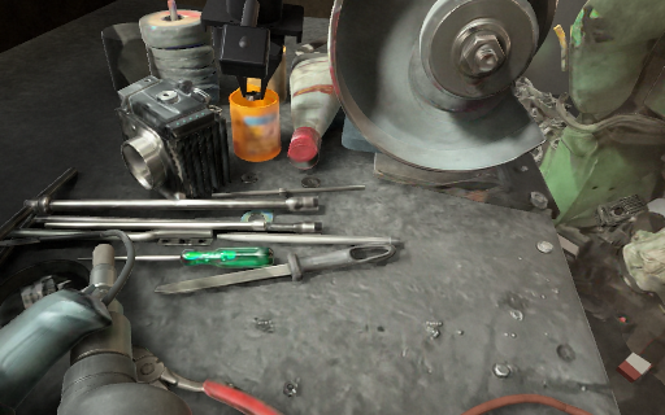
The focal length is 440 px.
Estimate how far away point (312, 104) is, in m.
0.578
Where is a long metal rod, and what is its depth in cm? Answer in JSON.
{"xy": [320, 237], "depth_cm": 43.3}
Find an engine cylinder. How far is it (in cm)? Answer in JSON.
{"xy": [187, 136], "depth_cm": 43.5}
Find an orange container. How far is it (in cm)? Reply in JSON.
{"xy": [265, 130], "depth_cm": 52.7}
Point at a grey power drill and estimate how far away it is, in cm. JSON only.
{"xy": [57, 323], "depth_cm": 26.8}
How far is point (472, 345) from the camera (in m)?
0.364
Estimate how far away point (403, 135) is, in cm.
42.0
